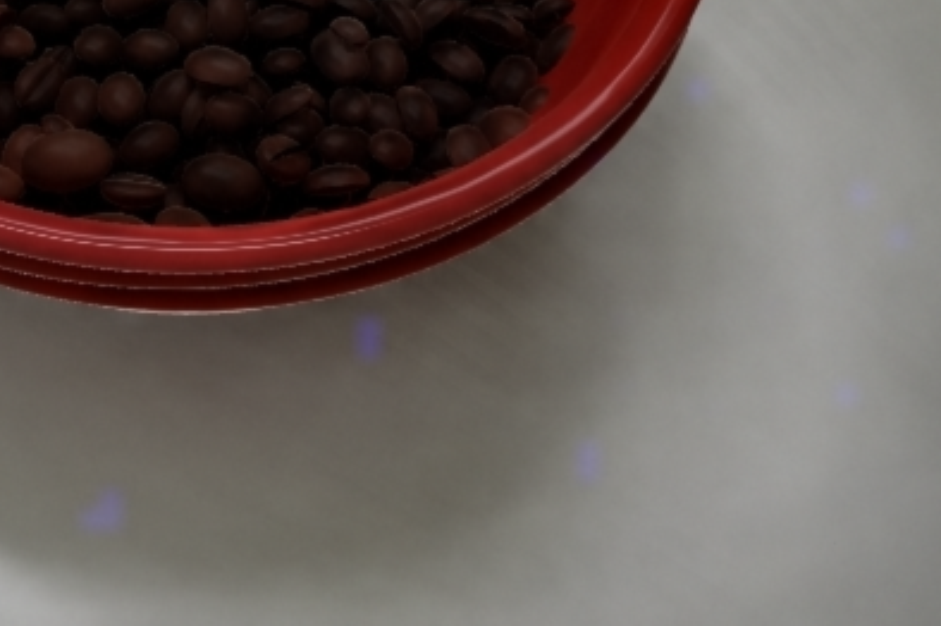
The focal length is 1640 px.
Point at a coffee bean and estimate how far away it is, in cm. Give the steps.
Pixel: (41, 158)
Endpoints: (21, 161), (111, 161)
Size in pixels = 111 - 21 = 90 px
True size ≈ 1.3 cm
Depth = focal length * true size / size in pixels = 1640 * 1.3 / 90 = 23.7 cm
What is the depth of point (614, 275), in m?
0.29
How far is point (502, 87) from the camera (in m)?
0.26
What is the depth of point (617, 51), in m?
0.23
